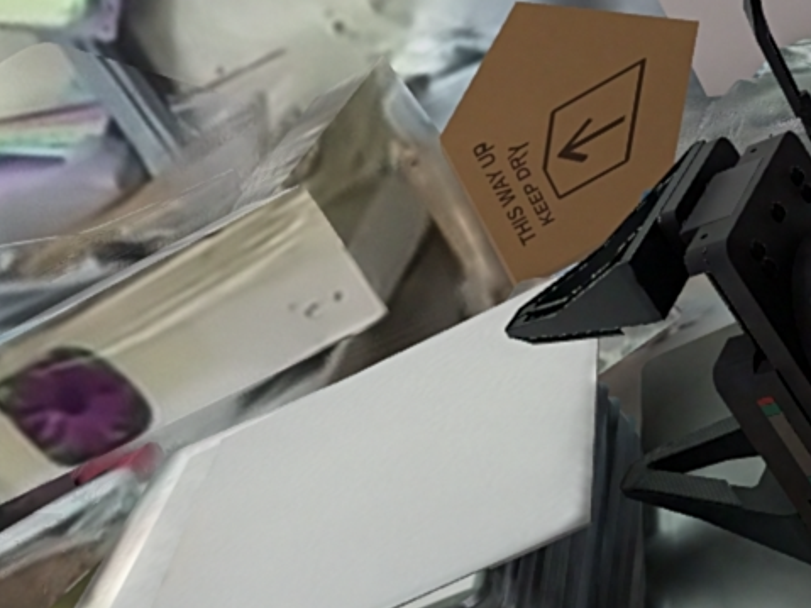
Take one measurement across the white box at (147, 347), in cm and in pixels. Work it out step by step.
Real size ~ 8.7 cm
Opposite edges: (113, 274), (181, 418)
Size in pixels = sqrt((181 - 113)**2 + (418 - 274)**2) = 159 px
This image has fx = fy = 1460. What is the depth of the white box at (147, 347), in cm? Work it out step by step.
Distance from the camera = focal length * real size / size in pixels = 1460 * 8.7 / 159 = 79.9 cm
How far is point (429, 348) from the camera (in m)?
0.606
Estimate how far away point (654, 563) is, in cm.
48.8
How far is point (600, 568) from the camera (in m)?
0.505
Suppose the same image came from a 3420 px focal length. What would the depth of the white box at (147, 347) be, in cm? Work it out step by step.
Distance from the camera = focal length * real size / size in pixels = 3420 * 8.7 / 159 = 187.1 cm
